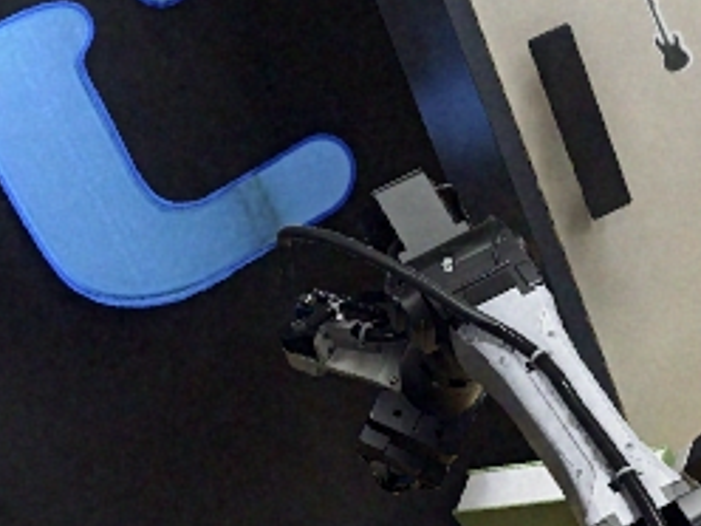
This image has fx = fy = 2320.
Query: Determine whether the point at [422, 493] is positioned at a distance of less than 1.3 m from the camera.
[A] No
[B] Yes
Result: [A] No
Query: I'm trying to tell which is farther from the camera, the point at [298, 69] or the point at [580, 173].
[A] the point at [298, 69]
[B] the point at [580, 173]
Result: [A] the point at [298, 69]
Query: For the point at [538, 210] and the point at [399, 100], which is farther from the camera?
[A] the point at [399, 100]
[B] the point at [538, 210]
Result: [A] the point at [399, 100]
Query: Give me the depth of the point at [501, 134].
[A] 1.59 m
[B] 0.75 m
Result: [A] 1.59 m
